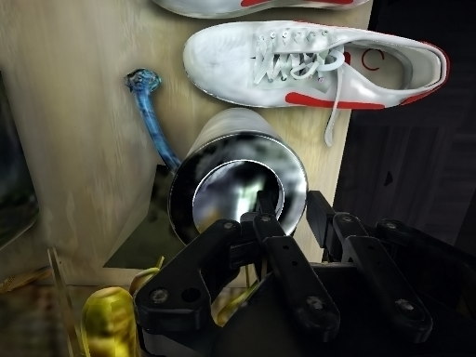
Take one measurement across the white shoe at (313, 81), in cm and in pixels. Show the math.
Real size ~ 22.4 cm
Edges: (182, 60), (416, 99)
Size in the image = sqrt((416 - 182)**2 + (99 - 60)**2) = 237 px
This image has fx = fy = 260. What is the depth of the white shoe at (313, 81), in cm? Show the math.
Depth = focal length * real size / size in the image = 260 * 22.4 / 237 = 24.6 cm
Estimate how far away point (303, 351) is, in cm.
6.6
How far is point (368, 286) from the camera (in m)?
0.08
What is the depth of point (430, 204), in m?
1.33
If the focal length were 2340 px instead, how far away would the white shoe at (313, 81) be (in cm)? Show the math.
Depth = focal length * real size / size in the image = 2340 * 22.4 / 237 = 221.2 cm
